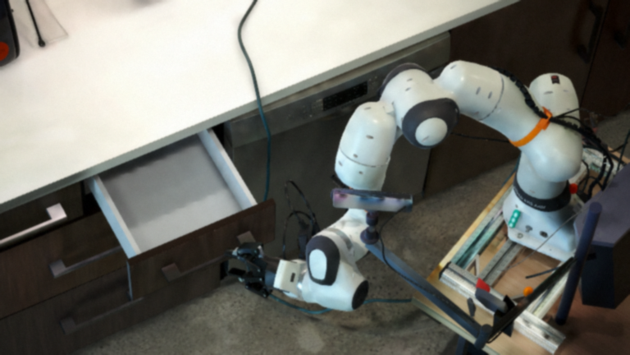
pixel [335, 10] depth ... 4.42 m
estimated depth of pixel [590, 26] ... 4.81 m
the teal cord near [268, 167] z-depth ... 4.41 m
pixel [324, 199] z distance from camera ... 4.79 m
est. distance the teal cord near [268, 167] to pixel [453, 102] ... 0.78 m
